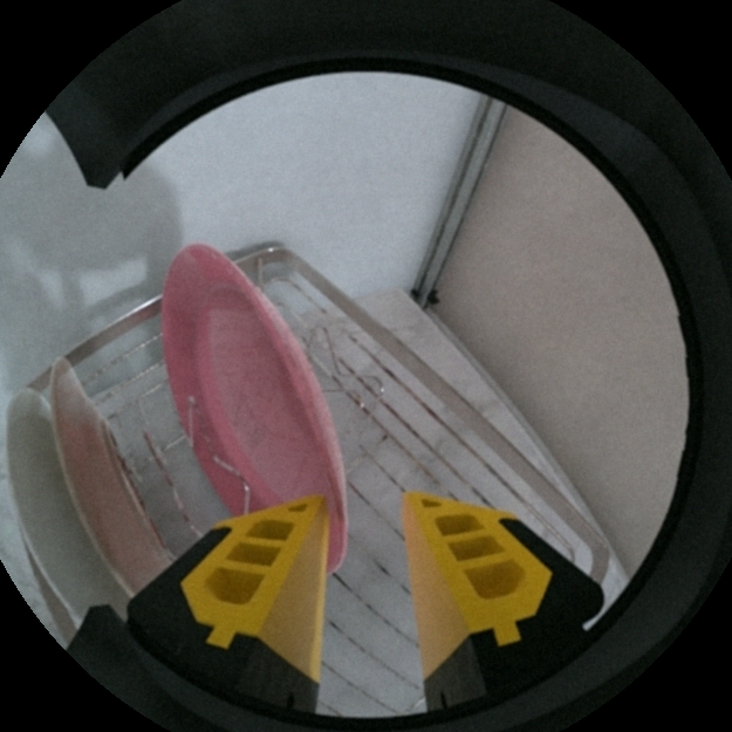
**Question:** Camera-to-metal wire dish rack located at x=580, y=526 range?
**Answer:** approximately 139 mm

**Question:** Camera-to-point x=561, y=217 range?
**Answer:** approximately 233 mm

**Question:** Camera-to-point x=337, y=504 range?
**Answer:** approximately 81 mm

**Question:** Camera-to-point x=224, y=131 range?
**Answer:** approximately 143 mm

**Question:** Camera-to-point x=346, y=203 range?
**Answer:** approximately 264 mm

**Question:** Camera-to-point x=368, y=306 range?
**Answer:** approximately 391 mm

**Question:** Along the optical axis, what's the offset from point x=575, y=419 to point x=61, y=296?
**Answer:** approximately -163 mm

